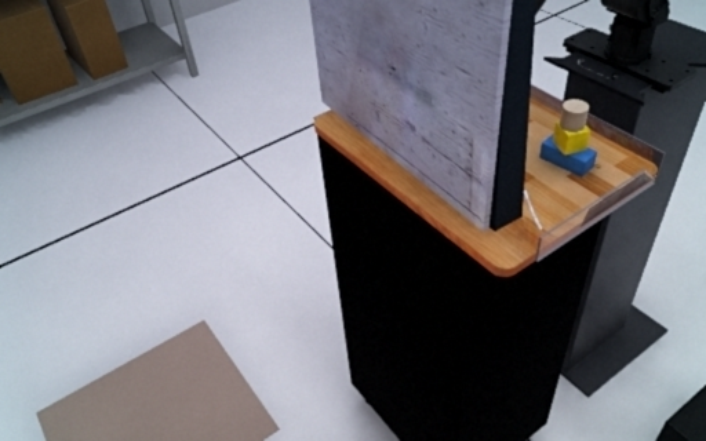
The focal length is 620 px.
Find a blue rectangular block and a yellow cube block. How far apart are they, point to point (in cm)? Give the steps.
Blue rectangular block: pixel (581, 164), depth ≈ 77.8 cm
Yellow cube block: pixel (563, 137), depth ≈ 77.5 cm
Difference across the image ≈ 4.2 cm
Depth difference = 77.8 - 77.5 = 0.3 cm
Straight-line distance = √(difference across the image² + depth difference²) = √(4.2² + 0.3²) = 4.2 cm
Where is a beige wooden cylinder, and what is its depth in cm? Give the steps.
Location: (571, 112)
Edges: (570, 132), (577, 99)
Size in the image = √((577 - 570)² + (132 - 99)²) = 34 px
Real size ≈ 4.2 cm
Distance from the camera = focal length × real size / size in the image = 620 × 4.2 / 34 = 76.6 cm
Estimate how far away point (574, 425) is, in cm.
133.8
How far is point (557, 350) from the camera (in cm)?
109.0
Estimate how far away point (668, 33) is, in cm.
102.4
